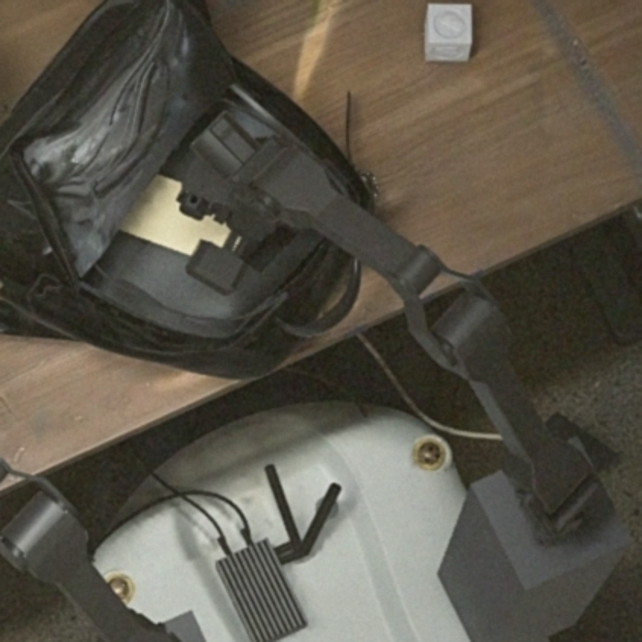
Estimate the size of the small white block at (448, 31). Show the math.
Physical span ≈ 6.9 cm
Opposite edges: (448, 4), (448, 60)
Span in the image = 60 − 4 = 56 px
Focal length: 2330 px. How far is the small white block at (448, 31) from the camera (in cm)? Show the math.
Depth = focal length × physical span ÷ span in the image = 2330 × 6.9 ÷ 56 = 287.1 cm
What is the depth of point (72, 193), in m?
2.601
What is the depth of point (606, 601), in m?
3.547
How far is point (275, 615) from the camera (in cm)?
317.9
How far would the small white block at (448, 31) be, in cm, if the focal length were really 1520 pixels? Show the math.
Depth = focal length × physical span ÷ span in the image = 1520 × 6.9 ÷ 56 = 187.3 cm
